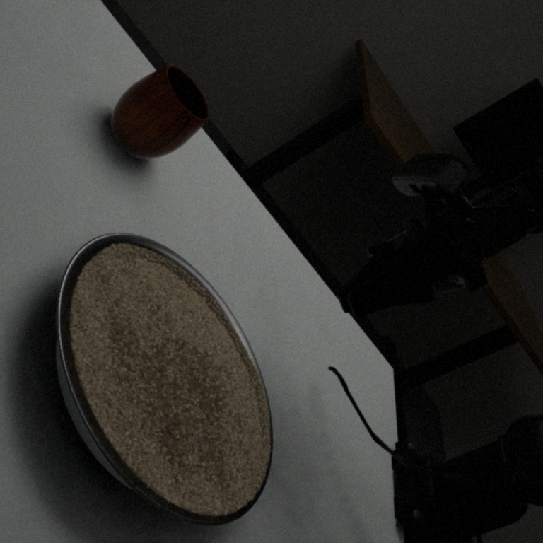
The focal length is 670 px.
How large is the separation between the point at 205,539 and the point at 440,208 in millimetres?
357

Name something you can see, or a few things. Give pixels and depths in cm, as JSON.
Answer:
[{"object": "wooden cup", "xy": [155, 131], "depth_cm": 63.8}, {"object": "rice", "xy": [140, 378], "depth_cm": 45.6}]

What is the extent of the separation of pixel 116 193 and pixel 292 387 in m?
0.280

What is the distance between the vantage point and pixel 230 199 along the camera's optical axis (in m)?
0.823

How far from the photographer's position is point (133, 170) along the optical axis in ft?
2.174

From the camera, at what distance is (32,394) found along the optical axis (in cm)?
42.6

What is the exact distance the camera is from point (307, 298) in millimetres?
878

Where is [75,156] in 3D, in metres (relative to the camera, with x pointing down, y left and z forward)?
(-0.101, 0.173, 0.590)

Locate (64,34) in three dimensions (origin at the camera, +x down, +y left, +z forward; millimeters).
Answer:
(-240, 209, 675)

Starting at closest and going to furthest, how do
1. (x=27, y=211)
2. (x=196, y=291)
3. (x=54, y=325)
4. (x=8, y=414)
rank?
(x=8, y=414)
(x=54, y=325)
(x=27, y=211)
(x=196, y=291)

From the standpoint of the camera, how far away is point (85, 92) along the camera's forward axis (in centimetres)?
65.5

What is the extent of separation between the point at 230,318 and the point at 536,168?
321 mm

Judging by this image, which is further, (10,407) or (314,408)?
(314,408)

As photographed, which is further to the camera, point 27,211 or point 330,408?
point 330,408

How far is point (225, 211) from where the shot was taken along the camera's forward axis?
0.796 m

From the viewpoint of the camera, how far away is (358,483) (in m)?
0.750

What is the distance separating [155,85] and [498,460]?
1.838ft

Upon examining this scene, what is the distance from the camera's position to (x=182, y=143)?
2.179 feet
